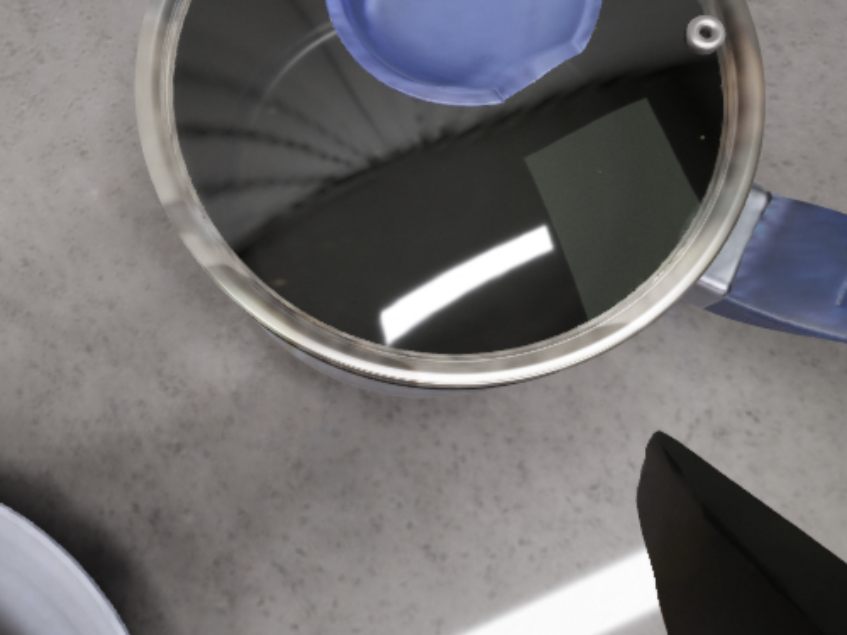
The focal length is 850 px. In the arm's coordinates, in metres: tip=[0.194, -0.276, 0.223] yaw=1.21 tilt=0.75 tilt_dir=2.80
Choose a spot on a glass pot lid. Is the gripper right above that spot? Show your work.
Glass pot lid: at (471, 26)
Going straight down, the gripper lands at: (329, 477)
Gap right in the image ≈ 0.037 m
Gap up in the image ≈ 0.102 m
Image right, in the arm's axes = (cos(yaw), sin(yaw)) = (cos(1.21), sin(1.21)) = (0.353, 0.936)
Image up, in the arm's axes = (-sin(yaw), cos(yaw)) = (-0.936, 0.353)
Move = gap right * image right + gap up * image up = 0.037 * (0.353, 0.936) + 0.102 * (-0.936, 0.353) = (-0.082, 0.071) m
New position = tip + move = (0.194, -0.276) + (-0.082, 0.071) = (0.112, -0.205) m
Length of the move = sqrt((-0.082)^2 + 0.071^2) = 0.108 m
Lined up (within 0.02 m)? 0.108 >= 0.02, so no
